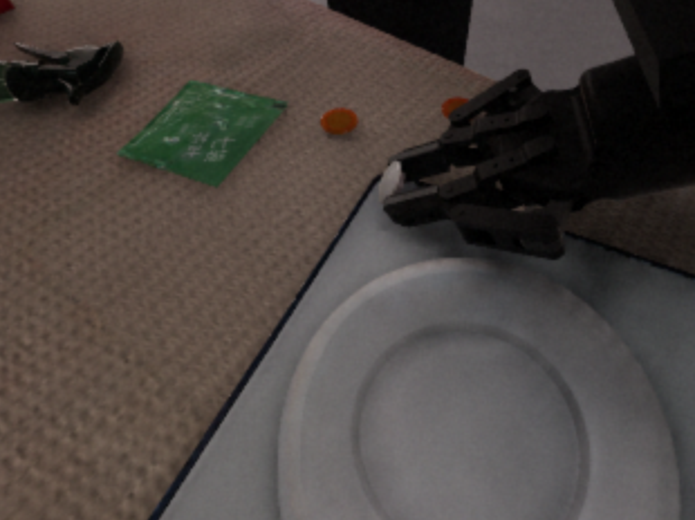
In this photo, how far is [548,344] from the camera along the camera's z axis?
0.24m

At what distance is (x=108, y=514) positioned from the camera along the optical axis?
0.775 ft

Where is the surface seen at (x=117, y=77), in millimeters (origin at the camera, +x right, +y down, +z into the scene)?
(-198, -163, 417)

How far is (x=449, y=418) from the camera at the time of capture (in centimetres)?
23.3

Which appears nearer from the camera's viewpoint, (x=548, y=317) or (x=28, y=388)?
(x=548, y=317)

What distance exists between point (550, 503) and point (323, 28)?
429 mm

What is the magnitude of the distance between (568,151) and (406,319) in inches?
4.97

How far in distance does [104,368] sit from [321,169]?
18.0 centimetres

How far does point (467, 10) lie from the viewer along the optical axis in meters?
0.58

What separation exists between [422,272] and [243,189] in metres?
0.15

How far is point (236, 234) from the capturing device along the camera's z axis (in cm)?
31.4

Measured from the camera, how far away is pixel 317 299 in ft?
0.91

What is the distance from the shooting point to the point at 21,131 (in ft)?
1.27

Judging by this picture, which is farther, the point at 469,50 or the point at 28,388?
the point at 469,50

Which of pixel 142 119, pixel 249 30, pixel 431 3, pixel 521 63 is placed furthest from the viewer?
pixel 521 63

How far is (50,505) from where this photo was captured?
0.24 meters

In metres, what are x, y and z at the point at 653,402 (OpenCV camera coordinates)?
(0.149, 0.068, 0.211)

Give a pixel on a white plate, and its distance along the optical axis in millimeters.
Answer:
[498,480], 217 millimeters

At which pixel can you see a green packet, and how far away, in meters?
(187, 144), 0.355 meters
